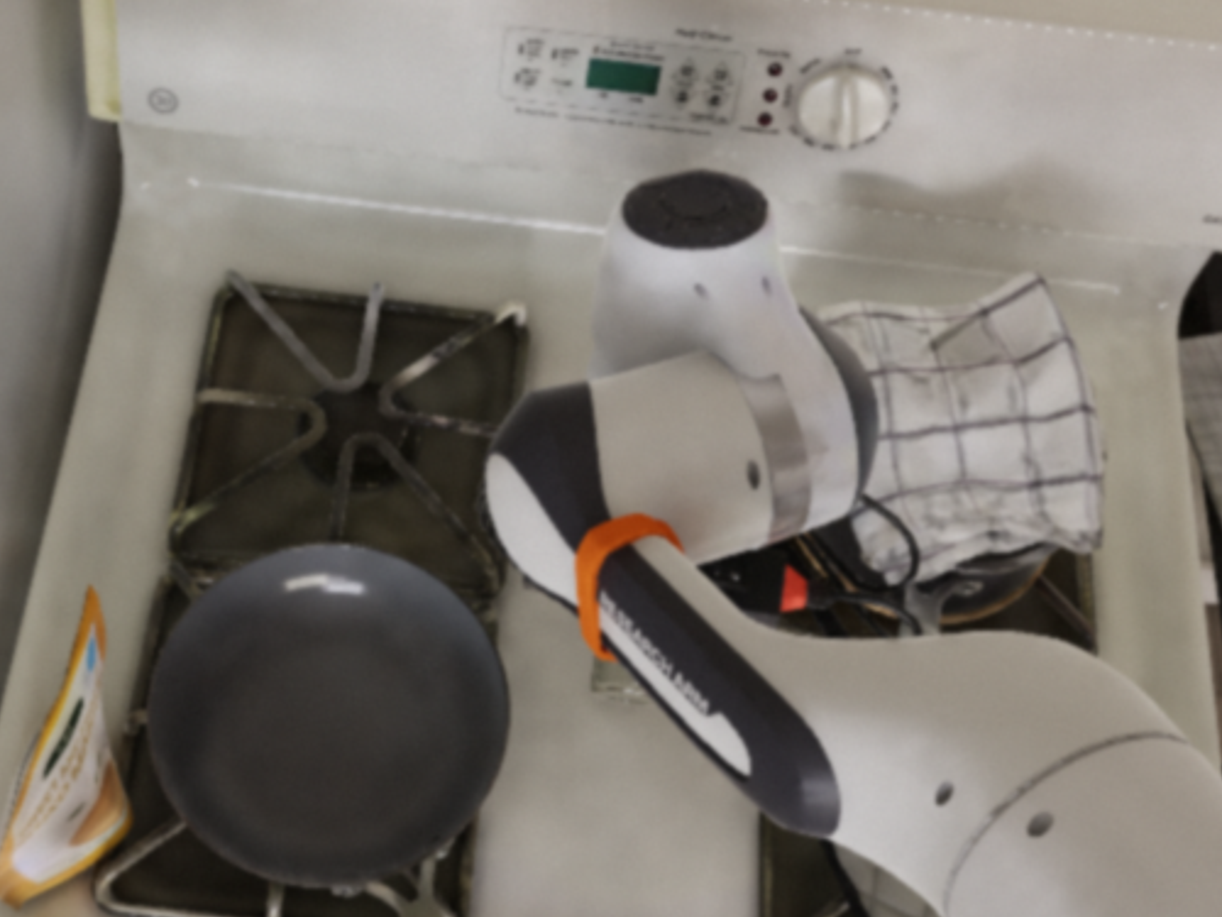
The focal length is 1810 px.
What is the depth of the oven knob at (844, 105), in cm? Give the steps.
Real size ≈ 5.4 cm
Edge pixels: (804, 126), (884, 86)
Size in pixels = √((884 − 804)² + (126 − 86)²) = 89 px
Distance from the camera = focal length × real size / size in pixels = 1810 × 5.4 / 89 = 109.8 cm
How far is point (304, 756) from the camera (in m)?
1.059
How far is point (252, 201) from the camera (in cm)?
128.1
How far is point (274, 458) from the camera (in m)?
1.154
